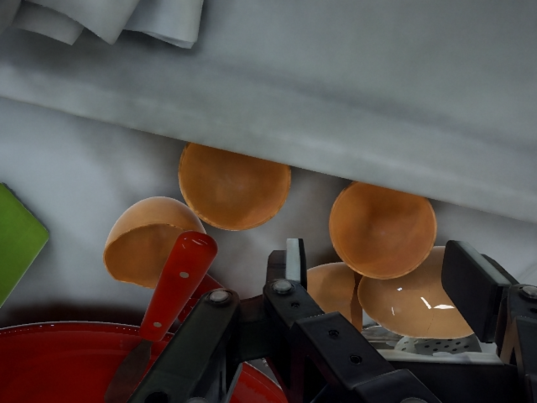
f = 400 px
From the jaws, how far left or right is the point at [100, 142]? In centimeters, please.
left 11.7 centimeters
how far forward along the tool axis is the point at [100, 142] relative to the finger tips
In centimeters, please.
1.3 centimeters
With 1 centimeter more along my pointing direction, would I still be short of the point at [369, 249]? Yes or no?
yes
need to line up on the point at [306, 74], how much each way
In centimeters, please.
left 2.9 centimeters, up 7.3 centimeters
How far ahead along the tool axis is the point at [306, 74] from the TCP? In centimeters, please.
1.0 centimeters
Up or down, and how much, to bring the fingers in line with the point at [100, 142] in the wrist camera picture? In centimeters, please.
up 4.5 centimeters
